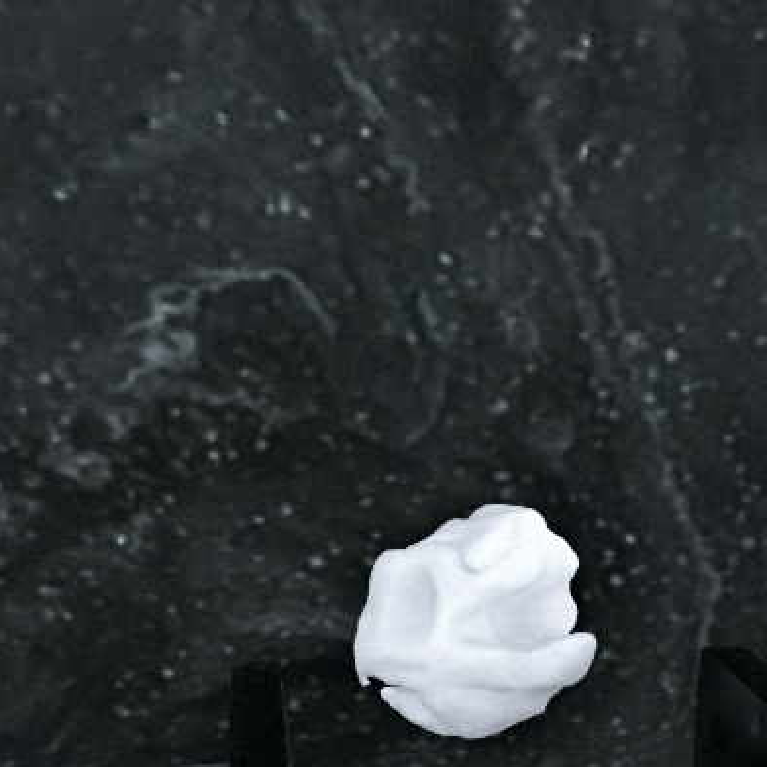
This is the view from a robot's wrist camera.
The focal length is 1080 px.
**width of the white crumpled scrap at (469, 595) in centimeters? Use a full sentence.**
The estimated width of the white crumpled scrap at (469, 595) is 3.8 cm.

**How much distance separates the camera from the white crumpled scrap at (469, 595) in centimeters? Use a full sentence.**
In this image, the depth of the white crumpled scrap at (469, 595) is roughly 16.7 cm.

